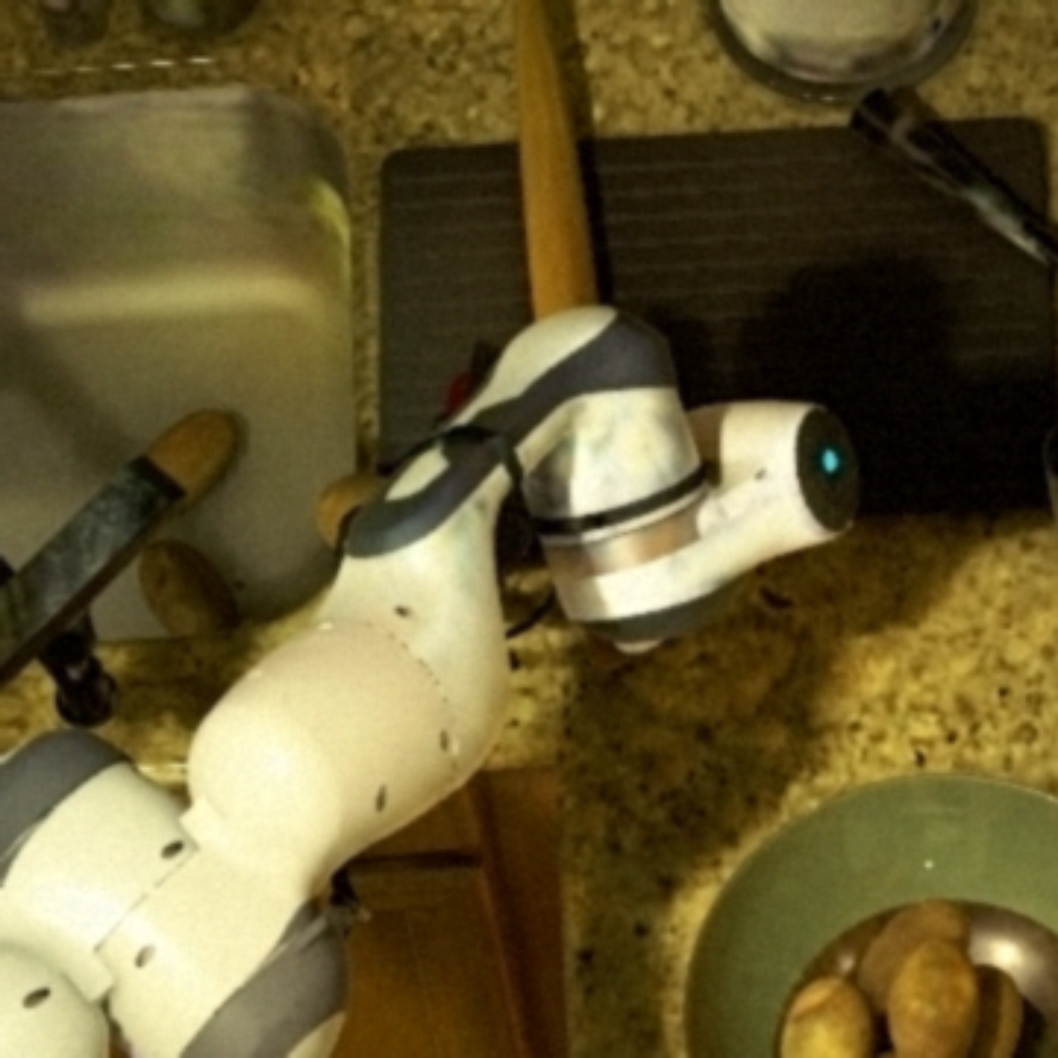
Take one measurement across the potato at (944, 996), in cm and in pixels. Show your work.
Actual size: about 4.9 cm
Endpoints: (891, 996), (978, 996)
Size in the image = 978 - 891 = 87 px
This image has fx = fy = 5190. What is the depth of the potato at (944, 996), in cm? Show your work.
Depth = focal length * actual size / size in the image = 5190 * 4.9 / 87 = 292.3 cm
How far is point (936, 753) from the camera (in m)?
3.096
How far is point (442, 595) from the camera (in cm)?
261.4
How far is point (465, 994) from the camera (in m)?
3.458
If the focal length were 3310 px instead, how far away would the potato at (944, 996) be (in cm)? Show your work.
Depth = focal length * actual size / size in the image = 3310 * 4.9 / 87 = 186.4 cm
